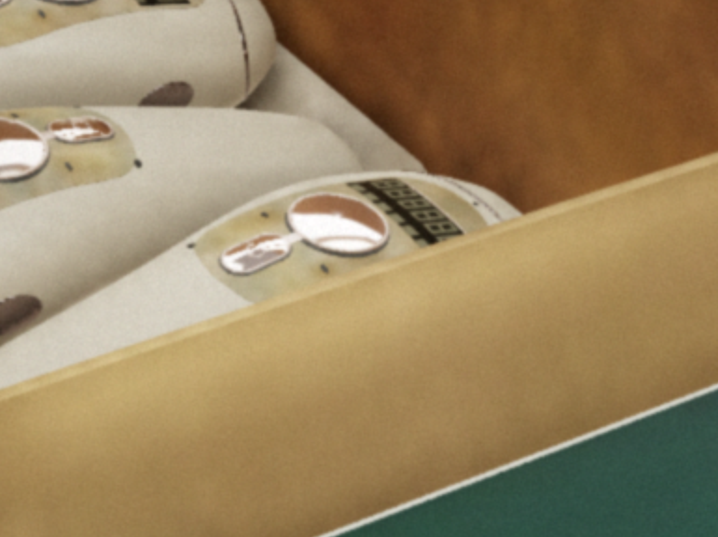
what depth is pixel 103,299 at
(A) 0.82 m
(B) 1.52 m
A
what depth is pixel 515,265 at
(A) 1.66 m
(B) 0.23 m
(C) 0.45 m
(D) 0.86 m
C
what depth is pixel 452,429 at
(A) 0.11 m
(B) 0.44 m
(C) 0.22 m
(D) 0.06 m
B
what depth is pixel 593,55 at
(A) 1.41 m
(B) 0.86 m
B
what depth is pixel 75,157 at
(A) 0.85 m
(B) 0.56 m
A
